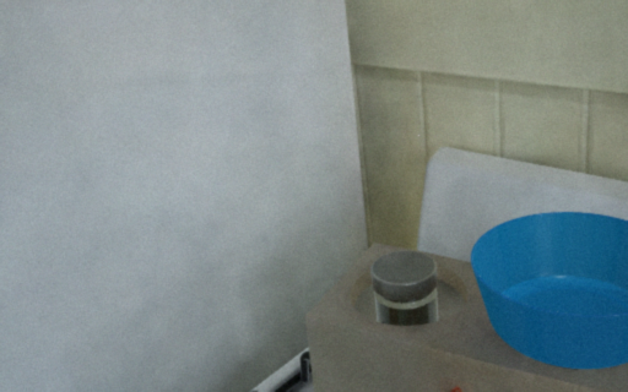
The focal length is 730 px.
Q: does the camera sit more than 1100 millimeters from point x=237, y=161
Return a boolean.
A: False
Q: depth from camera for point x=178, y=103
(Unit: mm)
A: 539 millimeters
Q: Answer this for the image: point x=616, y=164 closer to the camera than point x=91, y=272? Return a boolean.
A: False
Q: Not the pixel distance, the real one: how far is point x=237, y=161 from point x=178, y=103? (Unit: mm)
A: 79 millimeters
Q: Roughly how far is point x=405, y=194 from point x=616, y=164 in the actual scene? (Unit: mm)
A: 237 millimeters
